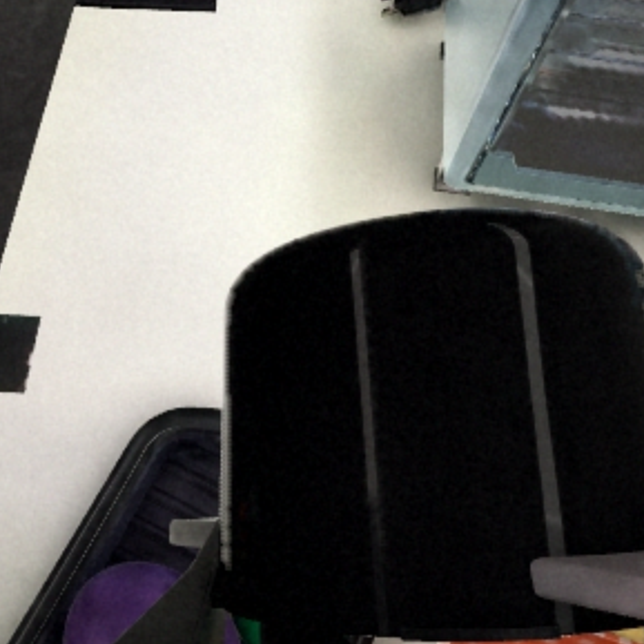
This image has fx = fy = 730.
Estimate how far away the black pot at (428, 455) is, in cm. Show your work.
Actual size ≈ 8.0 cm
Opposite edges: (486, 207), (486, 641)
Size in the image = 641 - 207 = 434 px
Distance = focal length × actual size / size in the image = 730 × 8.0 / 434 = 13.5 cm
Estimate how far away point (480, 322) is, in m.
0.140
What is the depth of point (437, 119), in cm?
55.7
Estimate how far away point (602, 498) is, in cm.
13.4
